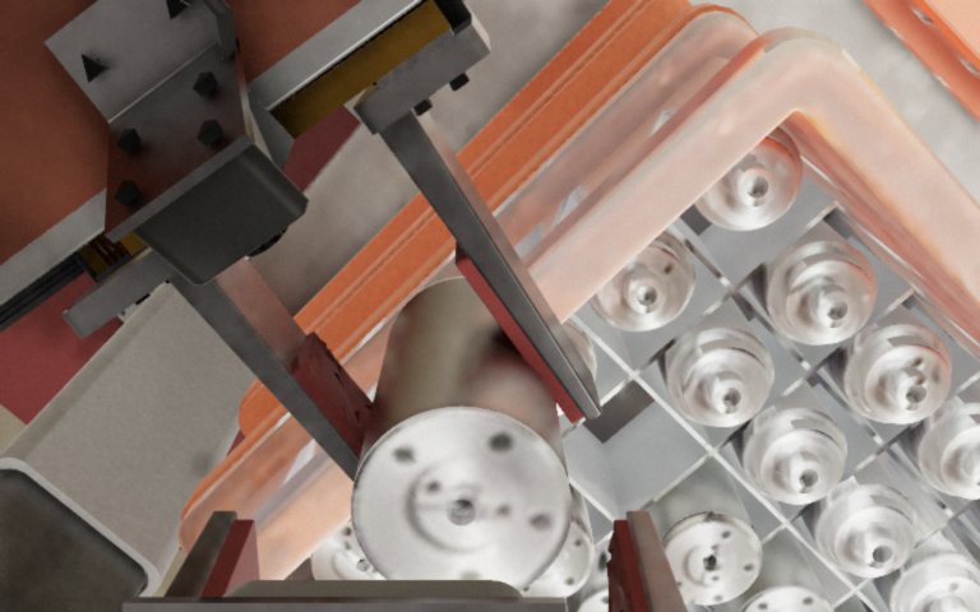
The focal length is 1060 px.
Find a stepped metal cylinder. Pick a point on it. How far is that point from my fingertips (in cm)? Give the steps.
Where the fingertips would meet: at (432, 577), depth ≈ 16.4 cm
Stepped metal cylinder: at (870, 501), depth ≈ 39.6 cm
Ahead = object depth − fingertip depth = 39.6 − 16.4 = 23.2 cm
Right of the fingertips ≈ 15.1 cm
Down from the fingertips ≈ 3.1 cm
Total distance = √(ahead² + right² + down²) = √(23.2² + 15.1² + 3.1²) = 27.9 cm
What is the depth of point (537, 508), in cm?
18.7
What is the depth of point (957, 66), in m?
0.645
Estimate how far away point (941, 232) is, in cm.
31.3
